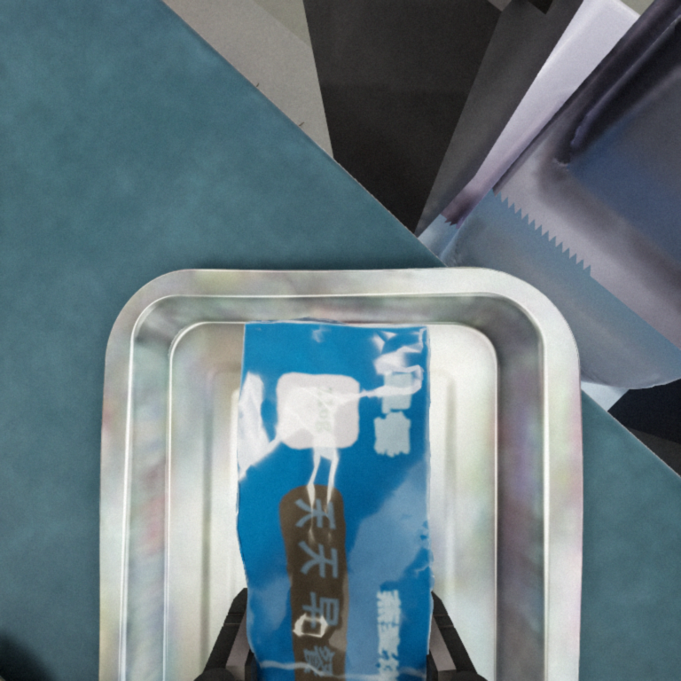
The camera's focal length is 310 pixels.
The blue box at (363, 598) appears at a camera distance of 3.4 inches.
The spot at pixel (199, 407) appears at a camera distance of 5.5 inches.
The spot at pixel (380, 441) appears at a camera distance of 3.3 inches.
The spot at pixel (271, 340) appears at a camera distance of 3.3 inches.
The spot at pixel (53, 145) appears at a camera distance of 5.9 inches.
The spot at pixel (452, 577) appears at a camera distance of 5.1 inches.
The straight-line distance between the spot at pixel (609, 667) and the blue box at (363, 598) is 4.9 inches.
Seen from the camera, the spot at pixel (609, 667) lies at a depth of 4.9 inches.
